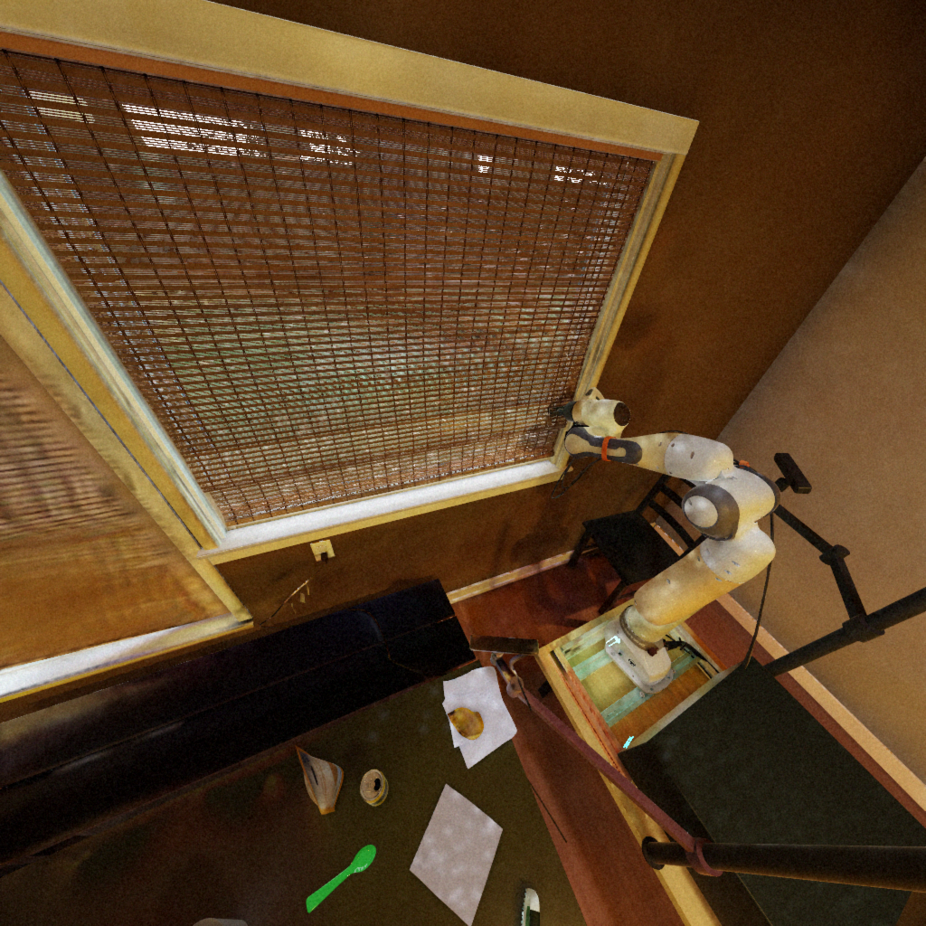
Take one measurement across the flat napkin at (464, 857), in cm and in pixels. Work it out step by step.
Actual size ≈ 16.9 cm
Edges: (422, 839), (489, 868)
Apparent size = sqrt((489 - 422)^2 + (868 - 839)^2) = 73 px
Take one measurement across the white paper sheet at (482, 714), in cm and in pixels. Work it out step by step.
Actual size ≈ 17.5 cm
Edges: (450, 726), (505, 706)
Apparent size = sqrt((505 - 450)^2 + (726 - 706)^2) = 59 px
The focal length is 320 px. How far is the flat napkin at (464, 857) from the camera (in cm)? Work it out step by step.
Distance from the camera = focal length * actual size / apparent size = 320 * 16.9 / 73 = 74.1 cm
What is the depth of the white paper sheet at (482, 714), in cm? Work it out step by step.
Distance from the camera = focal length * actual size / apparent size = 320 * 17.5 / 59 = 94.9 cm
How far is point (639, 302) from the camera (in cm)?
109.9
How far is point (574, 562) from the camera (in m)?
2.228
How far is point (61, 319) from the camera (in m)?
0.603
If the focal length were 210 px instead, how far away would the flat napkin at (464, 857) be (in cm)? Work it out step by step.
Distance from the camera = focal length * actual size / apparent size = 210 * 16.9 / 73 = 48.6 cm
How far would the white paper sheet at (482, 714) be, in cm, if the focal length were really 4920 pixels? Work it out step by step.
Distance from the camera = focal length * actual size / apparent size = 4920 * 17.5 / 59 = 1459.3 cm
